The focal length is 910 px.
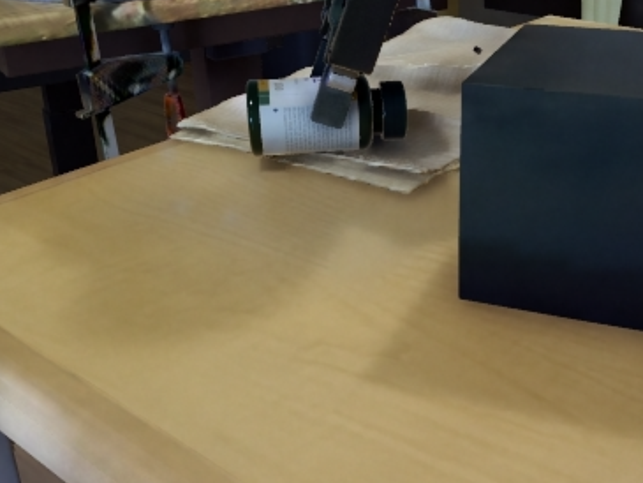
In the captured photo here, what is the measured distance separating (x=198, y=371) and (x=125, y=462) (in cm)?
5.9

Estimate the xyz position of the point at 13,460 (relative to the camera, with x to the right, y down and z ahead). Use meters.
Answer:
(-0.189, 0.135, 0.592)

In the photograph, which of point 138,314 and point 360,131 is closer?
point 138,314

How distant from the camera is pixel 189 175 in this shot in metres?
0.608

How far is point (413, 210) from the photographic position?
1.768ft

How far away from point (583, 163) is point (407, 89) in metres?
0.368

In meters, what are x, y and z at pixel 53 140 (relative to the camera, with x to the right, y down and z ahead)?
(-0.547, -0.210, 1.933)

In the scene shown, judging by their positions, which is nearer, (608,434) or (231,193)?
(608,434)

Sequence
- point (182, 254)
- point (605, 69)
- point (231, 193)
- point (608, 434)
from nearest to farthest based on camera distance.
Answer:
1. point (608, 434)
2. point (605, 69)
3. point (182, 254)
4. point (231, 193)

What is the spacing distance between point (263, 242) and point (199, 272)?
44 millimetres

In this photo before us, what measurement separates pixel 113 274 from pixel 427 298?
165 mm

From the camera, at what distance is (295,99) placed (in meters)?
0.584

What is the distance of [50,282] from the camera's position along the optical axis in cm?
48.4

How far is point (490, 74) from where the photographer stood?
40.2cm

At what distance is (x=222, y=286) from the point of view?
0.469 m

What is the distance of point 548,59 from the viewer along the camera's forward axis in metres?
0.422

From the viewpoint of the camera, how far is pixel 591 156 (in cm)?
38.3
